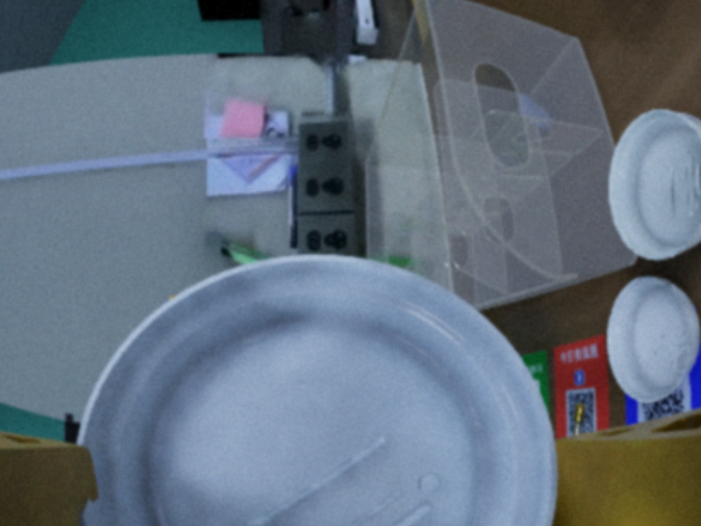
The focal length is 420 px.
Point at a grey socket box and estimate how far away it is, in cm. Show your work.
Pixel: (320, 209)
Endpoints: (297, 189), (352, 189)
Size in pixels = 352 - 297 = 55 px
Physical size ≈ 8.5 cm
Distance = focal length * physical size / size in pixels = 420 * 8.5 / 55 = 64.9 cm
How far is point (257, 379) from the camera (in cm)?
7.9
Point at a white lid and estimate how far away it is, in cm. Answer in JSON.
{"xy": [243, 415], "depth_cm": 7.5}
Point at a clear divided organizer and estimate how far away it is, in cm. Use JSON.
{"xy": [494, 188], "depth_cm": 23.3}
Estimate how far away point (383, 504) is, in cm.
6.4
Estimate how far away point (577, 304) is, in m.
0.302
